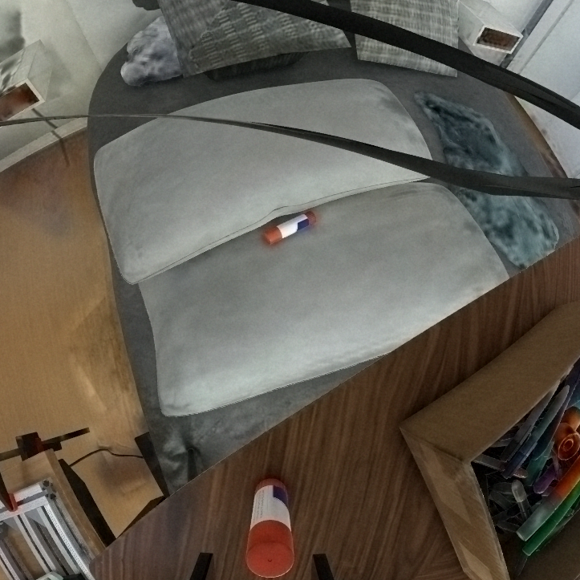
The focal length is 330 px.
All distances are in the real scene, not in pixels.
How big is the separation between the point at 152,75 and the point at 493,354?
1218 millimetres

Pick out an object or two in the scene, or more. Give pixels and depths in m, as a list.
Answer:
- glue stick (271,500): 0.190 m
- orange-capped highlighter (565,484): 0.175 m

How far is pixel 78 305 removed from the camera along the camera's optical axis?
3.964ft

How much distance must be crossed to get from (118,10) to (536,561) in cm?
181.1

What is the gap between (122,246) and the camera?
49.9 centimetres

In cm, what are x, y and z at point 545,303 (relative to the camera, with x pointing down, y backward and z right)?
(0.4, -28.7, 27.9)

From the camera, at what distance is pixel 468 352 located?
27.0cm

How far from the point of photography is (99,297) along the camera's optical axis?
48.14 inches

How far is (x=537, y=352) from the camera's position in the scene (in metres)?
0.215

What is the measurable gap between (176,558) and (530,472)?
321mm

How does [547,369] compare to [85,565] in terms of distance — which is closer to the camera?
[547,369]

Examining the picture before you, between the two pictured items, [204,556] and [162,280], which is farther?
[162,280]

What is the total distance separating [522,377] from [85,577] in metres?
0.674

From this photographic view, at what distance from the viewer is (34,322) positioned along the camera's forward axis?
1.175 m

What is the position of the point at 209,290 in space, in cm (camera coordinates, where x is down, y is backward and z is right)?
(-0.1, -59.1, -14.5)

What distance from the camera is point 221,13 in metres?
0.690

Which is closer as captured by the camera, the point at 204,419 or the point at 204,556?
the point at 204,556

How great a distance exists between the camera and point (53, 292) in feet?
3.987
